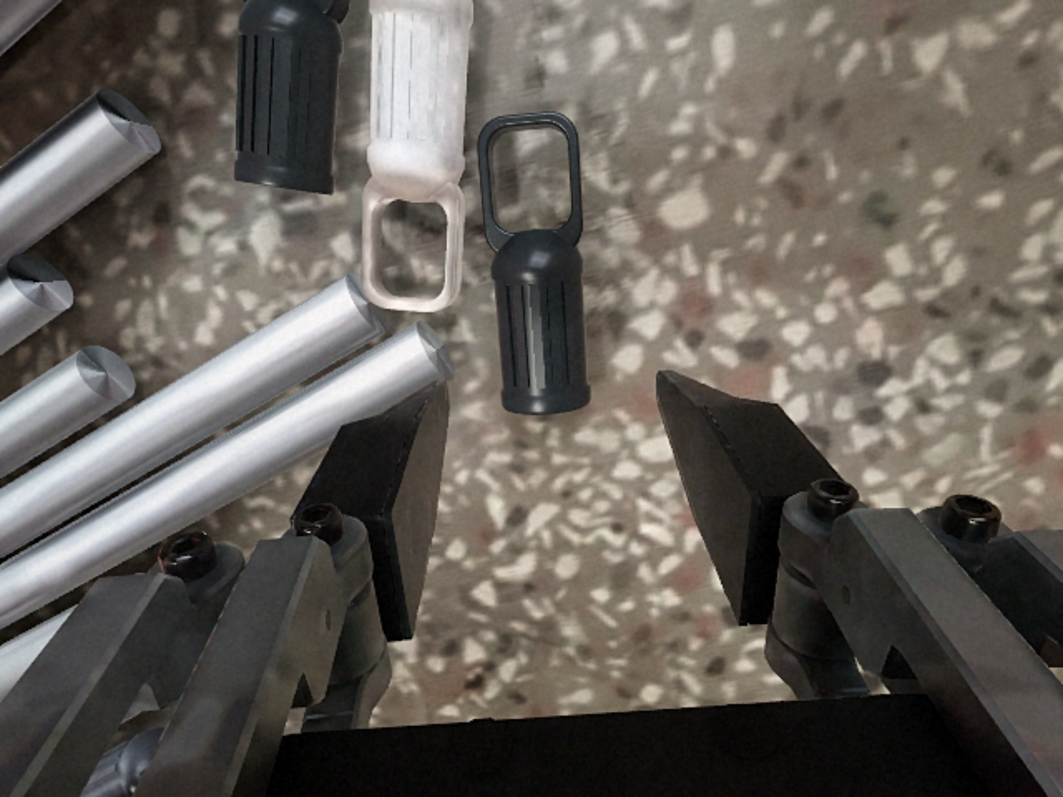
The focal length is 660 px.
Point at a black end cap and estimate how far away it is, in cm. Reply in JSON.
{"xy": [552, 288], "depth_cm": 17.9}
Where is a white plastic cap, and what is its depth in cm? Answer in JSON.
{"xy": [419, 93], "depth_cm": 17.0}
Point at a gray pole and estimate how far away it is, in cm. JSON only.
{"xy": [32, 193], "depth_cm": 19.4}
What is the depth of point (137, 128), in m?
0.197
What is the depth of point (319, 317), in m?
0.194
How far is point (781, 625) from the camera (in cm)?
7.8
